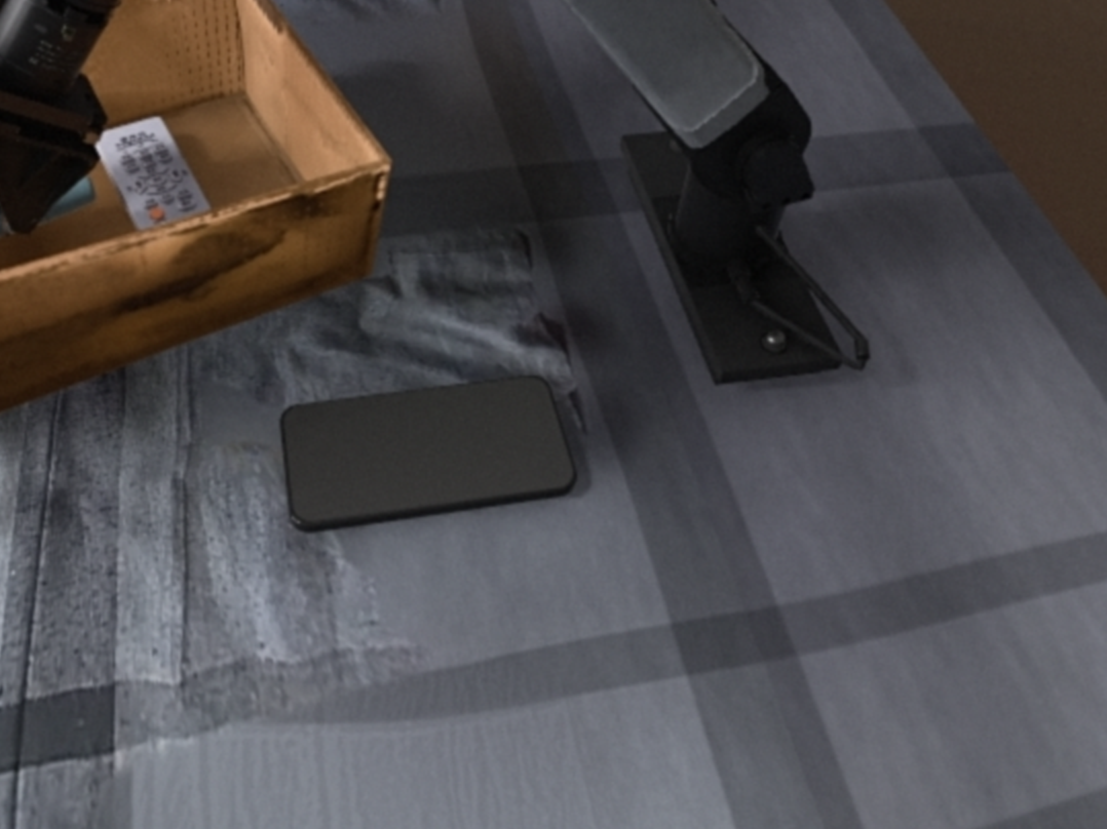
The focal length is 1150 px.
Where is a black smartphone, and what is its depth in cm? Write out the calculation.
Position in the image: (434, 456)
Edges: (283, 471), (564, 431)
Size in pixels = √((564 - 283)² + (471 - 431)²) = 284 px
True size ≈ 15.4 cm
Depth = focal length × true size / size in pixels = 1150 × 15.4 / 284 = 62.4 cm
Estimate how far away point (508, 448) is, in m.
0.625
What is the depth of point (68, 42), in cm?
60.9
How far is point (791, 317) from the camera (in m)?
0.678
